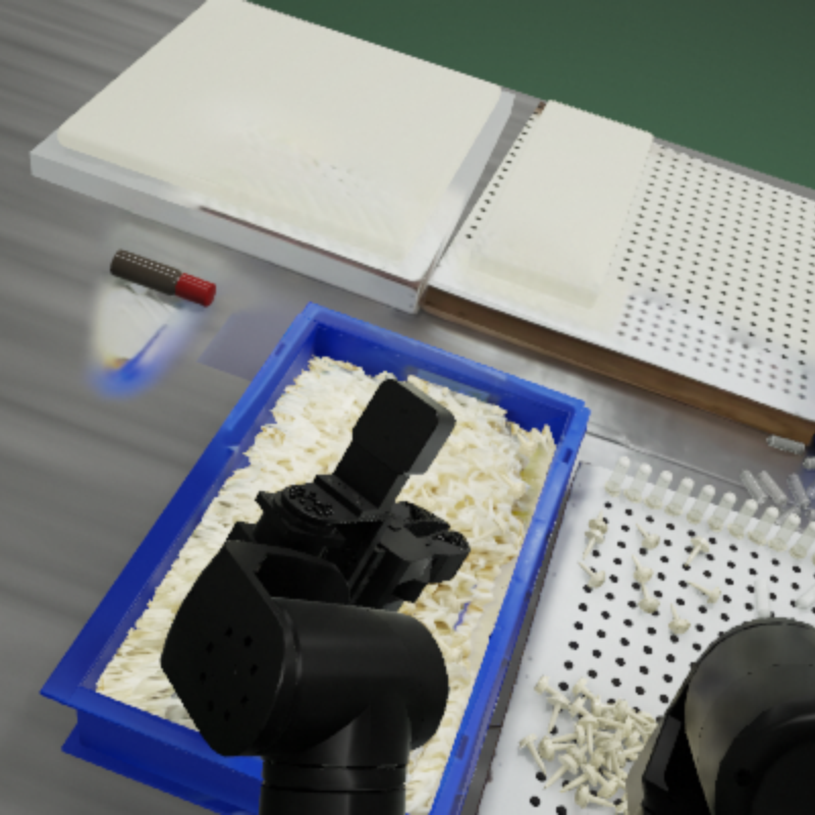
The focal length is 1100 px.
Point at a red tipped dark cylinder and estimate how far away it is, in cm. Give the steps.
Position in the image: (127, 261)
Edges: (112, 260), (213, 296)
Size in pixels = √((213 - 112)² + (296 - 260)²) = 107 px
Real size ≈ 13.6 cm
Depth = focal length × real size / size in pixels = 1100 × 13.6 / 107 = 139.8 cm
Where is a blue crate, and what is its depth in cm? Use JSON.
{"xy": [204, 783], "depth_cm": 95.0}
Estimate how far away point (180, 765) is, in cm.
94.0
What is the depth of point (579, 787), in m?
0.98
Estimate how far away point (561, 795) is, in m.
0.98
